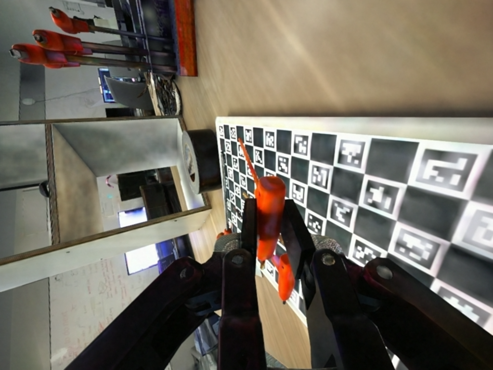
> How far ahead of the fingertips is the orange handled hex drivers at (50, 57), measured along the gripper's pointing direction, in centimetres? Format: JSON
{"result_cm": 24.6}
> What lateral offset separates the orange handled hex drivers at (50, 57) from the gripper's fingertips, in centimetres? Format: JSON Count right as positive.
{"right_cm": -30.3}
